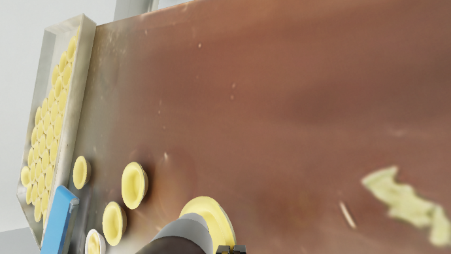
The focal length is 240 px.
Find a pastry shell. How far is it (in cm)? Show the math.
Position in the image: (71, 53)
Endpoints: (69, 62), (74, 35)
Size in pixels = sqrt((74 - 69)^2 + (62 - 35)^2) = 27 px
Physical size ≈ 7.7 cm
Distance = focal length * physical size / size in pixels = 240 * 7.7 / 27 = 68.4 cm
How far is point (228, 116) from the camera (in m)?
0.293
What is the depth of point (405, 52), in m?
0.183
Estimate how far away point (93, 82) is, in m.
0.588
